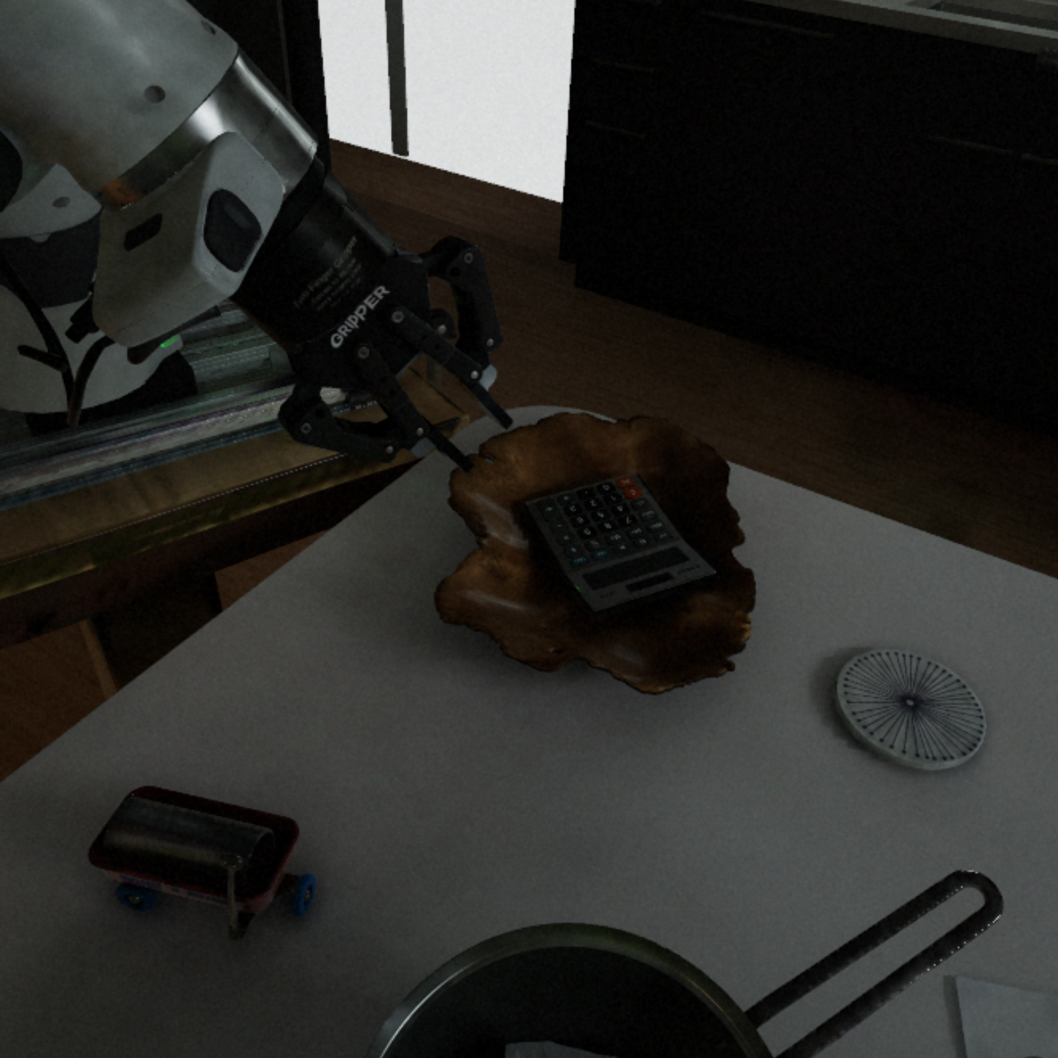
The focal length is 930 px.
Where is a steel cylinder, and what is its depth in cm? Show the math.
Location: (188, 832)
Opposite edges: (108, 825), (270, 863)
Size in the image = sqrt((270 - 108)**2 + (863 - 825)**2) = 166 px
Real size ~ 8.5 cm
Distance from the camera = focal length * real size / size in the image = 930 * 8.5 / 166 = 47.6 cm
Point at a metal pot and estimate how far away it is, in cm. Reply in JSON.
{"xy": [471, 1033], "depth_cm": 42.1}
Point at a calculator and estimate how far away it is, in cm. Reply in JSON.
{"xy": [640, 559], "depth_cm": 71.0}
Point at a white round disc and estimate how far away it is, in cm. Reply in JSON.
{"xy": [926, 724], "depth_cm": 63.4}
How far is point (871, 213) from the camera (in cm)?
226.0
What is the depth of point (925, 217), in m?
2.20
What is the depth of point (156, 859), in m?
0.48
